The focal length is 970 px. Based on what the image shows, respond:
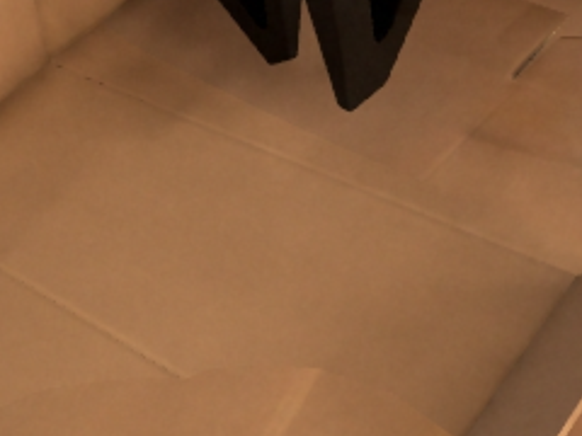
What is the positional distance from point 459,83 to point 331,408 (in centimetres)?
15.7

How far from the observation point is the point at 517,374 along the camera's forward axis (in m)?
0.296

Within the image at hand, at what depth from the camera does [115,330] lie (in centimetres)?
36.0

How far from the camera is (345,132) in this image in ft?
1.314

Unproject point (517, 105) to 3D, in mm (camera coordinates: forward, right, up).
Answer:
(384, 90, 44)

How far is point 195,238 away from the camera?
14.96 inches

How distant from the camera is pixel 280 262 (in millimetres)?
361

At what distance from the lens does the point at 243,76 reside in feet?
1.451

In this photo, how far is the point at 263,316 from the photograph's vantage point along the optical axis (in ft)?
1.137

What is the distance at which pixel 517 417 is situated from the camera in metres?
0.271

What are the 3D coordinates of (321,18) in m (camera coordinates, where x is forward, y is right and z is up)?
(0.174, 0.006, 0.035)

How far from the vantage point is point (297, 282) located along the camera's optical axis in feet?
1.157

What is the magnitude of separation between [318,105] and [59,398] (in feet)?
0.532

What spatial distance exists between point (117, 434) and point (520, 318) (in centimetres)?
14.2

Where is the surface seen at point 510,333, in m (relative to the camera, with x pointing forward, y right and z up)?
(0.313, 0.073, -0.038)
